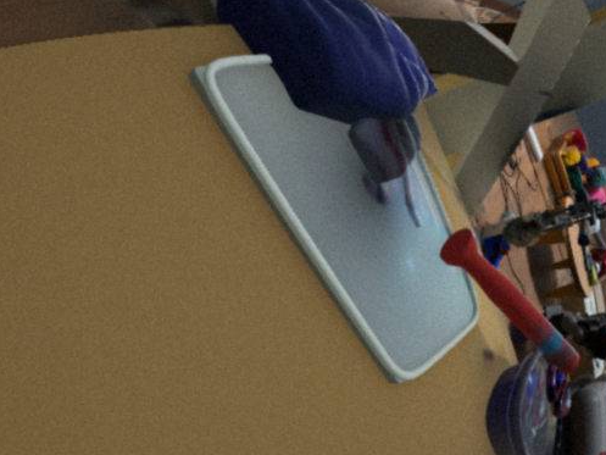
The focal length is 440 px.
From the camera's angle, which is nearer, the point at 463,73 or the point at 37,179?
the point at 37,179

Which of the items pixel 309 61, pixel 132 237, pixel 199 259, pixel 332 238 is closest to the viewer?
pixel 132 237

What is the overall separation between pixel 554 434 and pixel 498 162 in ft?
0.999

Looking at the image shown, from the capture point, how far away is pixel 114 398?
151 mm

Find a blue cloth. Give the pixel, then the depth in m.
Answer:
[333,50], 0.224 m

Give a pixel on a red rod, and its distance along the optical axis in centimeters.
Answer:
[526,322], 33.5 centimeters

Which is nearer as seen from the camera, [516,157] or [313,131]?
[313,131]

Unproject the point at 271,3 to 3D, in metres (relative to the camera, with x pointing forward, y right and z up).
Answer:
(0.221, -0.019, 0.124)

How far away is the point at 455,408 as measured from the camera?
0.316 metres

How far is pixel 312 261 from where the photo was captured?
0.769 feet

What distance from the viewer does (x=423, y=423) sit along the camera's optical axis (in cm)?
28.2

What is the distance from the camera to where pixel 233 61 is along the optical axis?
0.221 metres

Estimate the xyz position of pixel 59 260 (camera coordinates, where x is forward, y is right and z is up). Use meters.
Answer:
(0.150, -0.093, -0.013)

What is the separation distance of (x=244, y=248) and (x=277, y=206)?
28 millimetres

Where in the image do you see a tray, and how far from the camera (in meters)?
(313, 165), 0.254 meters

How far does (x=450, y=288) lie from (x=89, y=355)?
27.2cm

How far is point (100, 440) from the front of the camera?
0.142m

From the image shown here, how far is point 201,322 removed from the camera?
0.188 meters

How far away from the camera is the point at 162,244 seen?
0.603 feet

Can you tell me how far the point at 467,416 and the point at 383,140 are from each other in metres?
0.237
